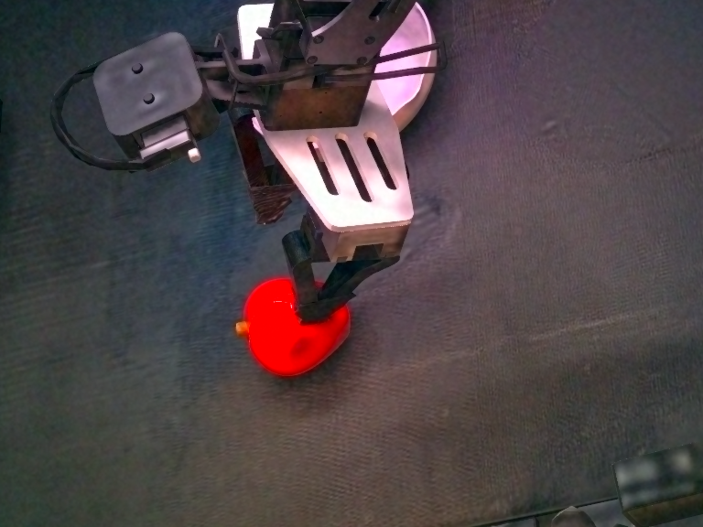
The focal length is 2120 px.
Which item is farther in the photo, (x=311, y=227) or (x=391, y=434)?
(x=391, y=434)

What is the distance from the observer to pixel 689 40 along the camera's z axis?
3.782 feet

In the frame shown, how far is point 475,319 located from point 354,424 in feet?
0.28

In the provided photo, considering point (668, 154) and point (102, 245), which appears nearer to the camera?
point (668, 154)

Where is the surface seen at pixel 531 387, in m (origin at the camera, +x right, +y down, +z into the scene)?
(0.092, 0.063, 1.082)

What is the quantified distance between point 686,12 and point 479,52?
121 mm

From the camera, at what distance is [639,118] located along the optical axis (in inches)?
44.88

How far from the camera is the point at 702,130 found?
1.12m

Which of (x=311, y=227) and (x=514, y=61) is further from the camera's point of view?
(x=514, y=61)

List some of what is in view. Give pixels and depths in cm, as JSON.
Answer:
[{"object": "red fruit", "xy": [259, 297], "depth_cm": 111.1}]

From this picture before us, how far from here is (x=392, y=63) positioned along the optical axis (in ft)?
4.01

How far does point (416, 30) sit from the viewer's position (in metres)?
1.22

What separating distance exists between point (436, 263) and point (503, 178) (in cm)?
6.1

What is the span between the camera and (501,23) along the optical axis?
1210 millimetres

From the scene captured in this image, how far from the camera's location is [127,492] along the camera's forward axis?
114.5 cm

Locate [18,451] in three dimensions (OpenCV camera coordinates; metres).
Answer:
(-0.187, 0.106, 1.188)

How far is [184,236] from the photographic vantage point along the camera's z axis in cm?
122.0

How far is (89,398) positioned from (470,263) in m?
0.23
